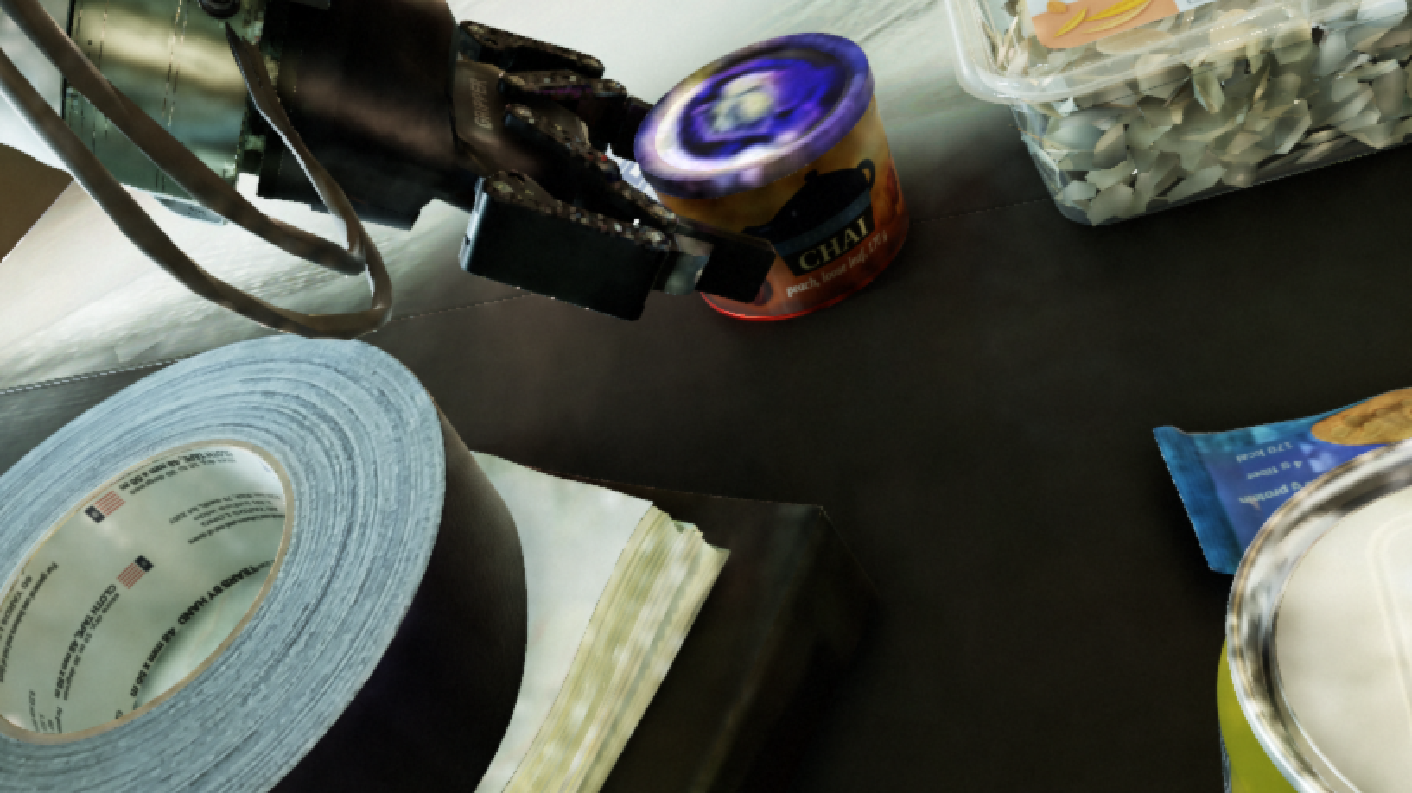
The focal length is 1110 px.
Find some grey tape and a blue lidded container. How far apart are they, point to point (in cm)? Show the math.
Grey tape: at (336, 740), depth ~ 20.3 cm
Blue lidded container: at (702, 139), depth ~ 38.8 cm
Gap in the image plane ~ 18.6 cm
Depth gap = 38.8 - 20.3 = 18.5 cm
Total distance = sqrt(gap in the image plane**2 + depth gap**2) = sqrt(18.6**2 + 18.5**2) = 26.2 cm
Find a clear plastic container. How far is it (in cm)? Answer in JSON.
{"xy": [1214, 128], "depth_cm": 33.4}
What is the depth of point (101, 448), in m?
0.286
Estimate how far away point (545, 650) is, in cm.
25.2
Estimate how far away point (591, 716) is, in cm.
25.6
